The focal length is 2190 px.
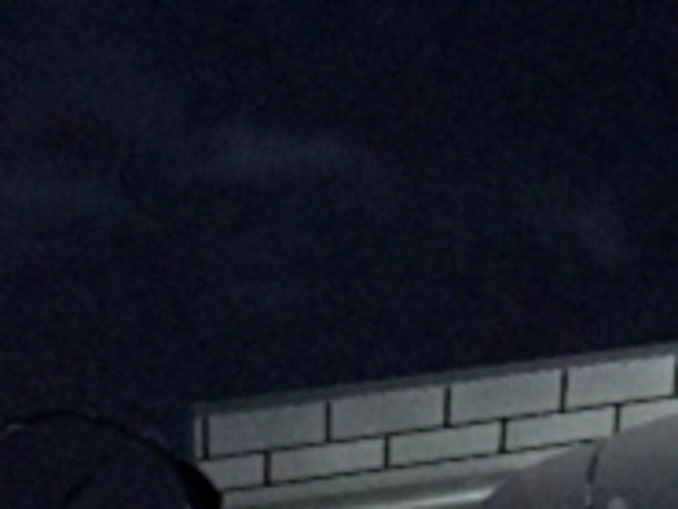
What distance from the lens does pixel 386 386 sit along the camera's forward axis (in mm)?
1396

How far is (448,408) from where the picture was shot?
1.408 m

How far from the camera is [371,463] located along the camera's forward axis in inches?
55.58

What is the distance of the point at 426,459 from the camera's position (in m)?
1.422

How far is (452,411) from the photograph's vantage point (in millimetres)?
1410

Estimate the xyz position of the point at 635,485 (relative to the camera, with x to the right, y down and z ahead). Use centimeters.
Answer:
(10.5, 8.2, 77.5)

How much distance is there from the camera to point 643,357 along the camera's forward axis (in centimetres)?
143.4

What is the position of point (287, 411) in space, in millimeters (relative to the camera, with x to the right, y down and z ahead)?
(-32, 99, 1375)

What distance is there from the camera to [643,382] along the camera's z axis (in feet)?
4.723

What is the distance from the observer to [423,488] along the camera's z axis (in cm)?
142.3

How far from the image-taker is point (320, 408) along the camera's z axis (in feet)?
4.530

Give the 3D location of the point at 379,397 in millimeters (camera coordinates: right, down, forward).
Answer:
(26, 91, 1389)
